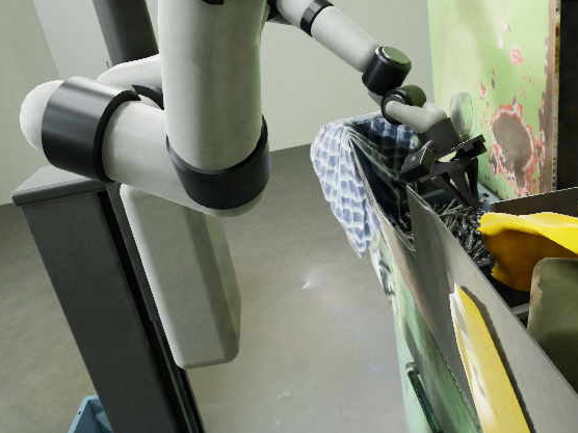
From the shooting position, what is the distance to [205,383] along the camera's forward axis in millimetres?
2140

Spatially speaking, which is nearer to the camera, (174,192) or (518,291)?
(174,192)

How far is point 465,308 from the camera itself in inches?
20.18

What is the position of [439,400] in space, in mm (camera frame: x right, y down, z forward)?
(245, 301, 895)

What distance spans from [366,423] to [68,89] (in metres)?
1.621

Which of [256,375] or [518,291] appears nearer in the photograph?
[518,291]

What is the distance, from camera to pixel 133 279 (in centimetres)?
72.0

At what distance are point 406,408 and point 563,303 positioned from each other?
3.770ft

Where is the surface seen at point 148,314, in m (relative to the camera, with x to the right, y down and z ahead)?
(-0.197, 0.136, 0.742)

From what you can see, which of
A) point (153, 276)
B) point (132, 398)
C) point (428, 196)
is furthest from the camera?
point (428, 196)

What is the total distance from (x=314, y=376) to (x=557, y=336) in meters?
1.707

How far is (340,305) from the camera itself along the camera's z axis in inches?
97.63

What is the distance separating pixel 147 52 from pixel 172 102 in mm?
275

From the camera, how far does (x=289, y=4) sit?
928mm

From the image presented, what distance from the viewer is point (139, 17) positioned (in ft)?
2.010

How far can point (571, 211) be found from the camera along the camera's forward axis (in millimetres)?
718

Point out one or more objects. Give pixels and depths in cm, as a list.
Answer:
- yellow cloth rag (560, 239): 51.0 cm

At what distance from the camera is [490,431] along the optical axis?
54.5 cm
